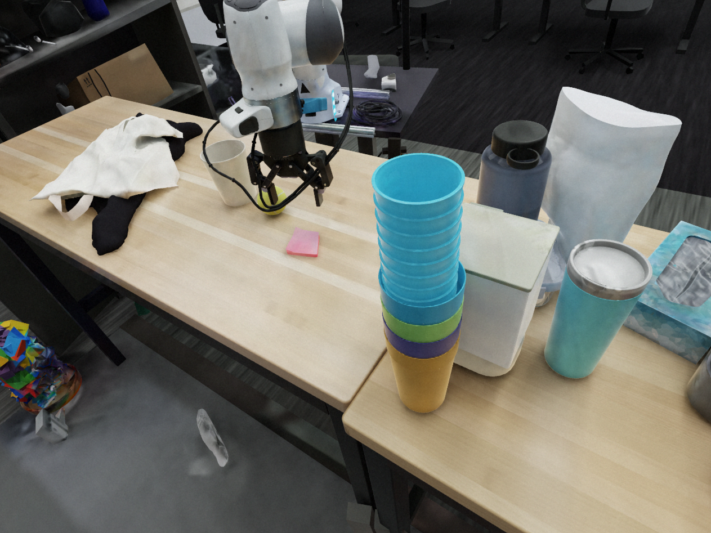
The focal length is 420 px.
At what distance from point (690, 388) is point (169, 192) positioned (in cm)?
107.6

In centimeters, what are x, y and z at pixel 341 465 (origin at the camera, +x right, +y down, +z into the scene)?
(-5.1, 71.5, 150.7)

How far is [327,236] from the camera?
2.798 ft

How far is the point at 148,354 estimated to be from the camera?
1.984 meters

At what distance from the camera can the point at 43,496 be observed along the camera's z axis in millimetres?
1555

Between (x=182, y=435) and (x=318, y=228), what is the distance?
1.251 m

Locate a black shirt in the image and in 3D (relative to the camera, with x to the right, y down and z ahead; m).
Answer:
(106, 221), at (-0.542, -0.098, 0.911)

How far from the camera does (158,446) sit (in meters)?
1.646

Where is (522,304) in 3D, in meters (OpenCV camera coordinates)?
(0.176, 0.040, 0.442)

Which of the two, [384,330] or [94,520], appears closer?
[384,330]

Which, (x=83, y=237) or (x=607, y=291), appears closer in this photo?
(x=607, y=291)

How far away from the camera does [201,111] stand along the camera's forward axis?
2.422 m

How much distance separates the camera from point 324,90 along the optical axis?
1.380m

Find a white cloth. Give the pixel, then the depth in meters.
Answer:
(133, 168), 0.997 meters

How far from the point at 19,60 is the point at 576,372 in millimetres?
2219

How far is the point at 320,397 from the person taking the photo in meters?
0.627

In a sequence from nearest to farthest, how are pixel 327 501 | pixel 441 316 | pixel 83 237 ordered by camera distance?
pixel 441 316 → pixel 83 237 → pixel 327 501

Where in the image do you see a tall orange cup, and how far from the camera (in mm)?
(426, 389), 510 mm

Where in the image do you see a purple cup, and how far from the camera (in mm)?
[403, 345], 449 mm

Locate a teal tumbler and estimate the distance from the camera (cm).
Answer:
(584, 301), 47.1 cm

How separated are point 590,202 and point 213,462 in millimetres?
1553

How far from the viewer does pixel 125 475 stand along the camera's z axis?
1.576m
